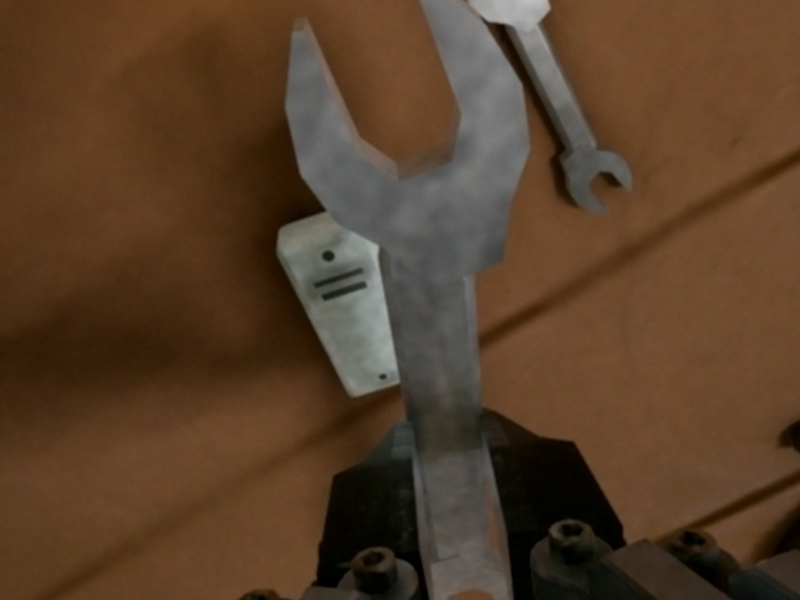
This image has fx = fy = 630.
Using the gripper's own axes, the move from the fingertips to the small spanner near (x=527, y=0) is 1.6 cm right, 8.7 cm up and 0.5 cm forward.
